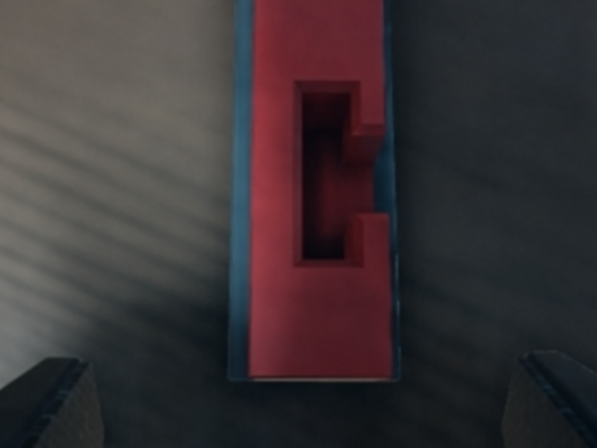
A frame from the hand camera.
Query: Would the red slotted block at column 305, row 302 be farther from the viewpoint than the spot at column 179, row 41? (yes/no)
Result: No.
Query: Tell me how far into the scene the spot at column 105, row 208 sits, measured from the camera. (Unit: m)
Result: About 0.122m.
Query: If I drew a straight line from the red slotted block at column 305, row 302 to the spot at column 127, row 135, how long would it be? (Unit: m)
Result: About 0.049m.
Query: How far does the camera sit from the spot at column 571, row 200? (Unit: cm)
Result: About 12.3cm.
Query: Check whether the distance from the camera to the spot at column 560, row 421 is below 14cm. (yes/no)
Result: Yes.
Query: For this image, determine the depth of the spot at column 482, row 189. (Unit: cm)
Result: About 12.4cm.
